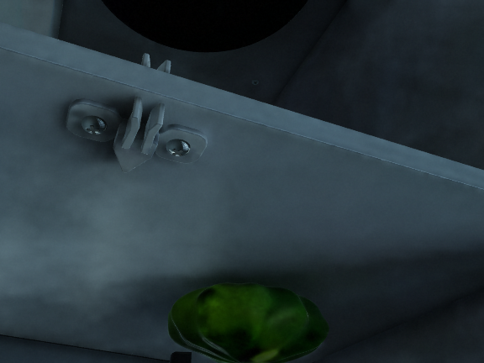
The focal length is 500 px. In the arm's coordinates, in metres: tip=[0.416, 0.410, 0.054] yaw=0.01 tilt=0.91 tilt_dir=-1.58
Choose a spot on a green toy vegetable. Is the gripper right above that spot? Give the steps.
Green toy vegetable: at (250, 317)
Going straight down, the gripper lands at: (283, 224)
Error right in the picture ≈ -0.007 m
Error up in the picture ≈ -0.042 m
Picture right, in the arm's axes = (cos(yaw), sin(yaw)) = (cos(0.01), sin(0.01)) = (1.000, 0.010)
Picture up, in the arm's axes = (-sin(yaw), cos(yaw)) = (-0.010, 1.000)
Move = error right · picture right + error up · picture up = -0.007 · (1.000, 0.010) + (-0.042) · (-0.010, 1.000) = (-0.007, -0.042) m
Target = tip + move = (0.416, 0.410) + (-0.007, -0.042) = (0.409, 0.368) m
Length of the move = √((-0.007)² + (-0.042)²) = 0.043 m
Lined up (within 0.02 m)? 0.043 ≥ 0.02, so no
